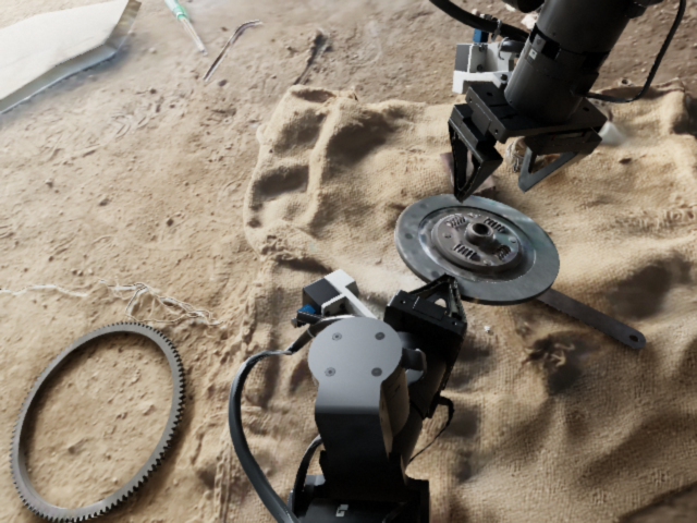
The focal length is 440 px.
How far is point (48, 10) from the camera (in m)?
1.190
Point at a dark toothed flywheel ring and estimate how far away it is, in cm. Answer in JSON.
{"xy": [34, 500], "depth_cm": 54.0}
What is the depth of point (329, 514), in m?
0.263
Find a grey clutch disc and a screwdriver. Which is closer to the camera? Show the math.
Grey clutch disc: at (503, 272), depth ≈ 45.9 cm
Screwdriver: at (171, 5), depth ≈ 102.5 cm
Depths: 45.9 < 102.5
Closer to the camera: grey clutch disc
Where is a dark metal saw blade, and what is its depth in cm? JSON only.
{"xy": [614, 329], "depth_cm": 48.4}
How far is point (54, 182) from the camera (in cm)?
83.6
